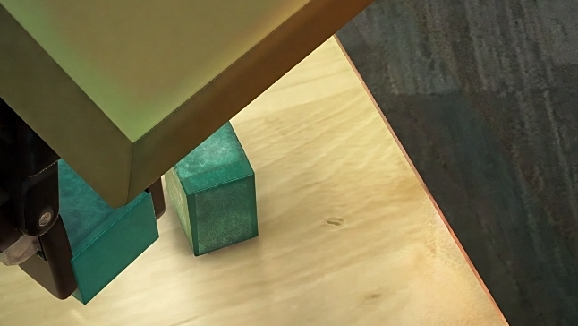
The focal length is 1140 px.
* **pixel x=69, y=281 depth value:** 32.6 cm.
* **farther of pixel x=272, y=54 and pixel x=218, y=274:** Pixel x=218, y=274.
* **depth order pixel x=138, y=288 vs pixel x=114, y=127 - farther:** Pixel x=138, y=288.
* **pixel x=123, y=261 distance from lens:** 34.4 cm.
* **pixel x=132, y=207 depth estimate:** 33.2 cm.
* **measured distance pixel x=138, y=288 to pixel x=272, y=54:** 28.1 cm.
